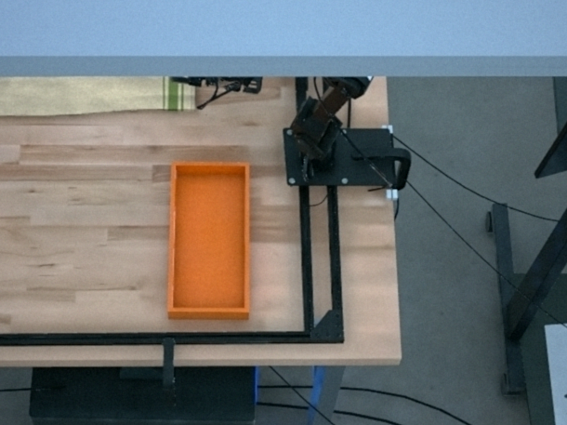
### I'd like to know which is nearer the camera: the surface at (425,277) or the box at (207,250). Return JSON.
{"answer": "box at (207,250)"}

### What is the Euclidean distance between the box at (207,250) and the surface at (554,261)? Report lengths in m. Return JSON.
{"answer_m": 0.8}

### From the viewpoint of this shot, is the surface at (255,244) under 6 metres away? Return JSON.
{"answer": true}

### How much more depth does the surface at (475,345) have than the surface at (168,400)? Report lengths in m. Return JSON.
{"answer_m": 0.9}

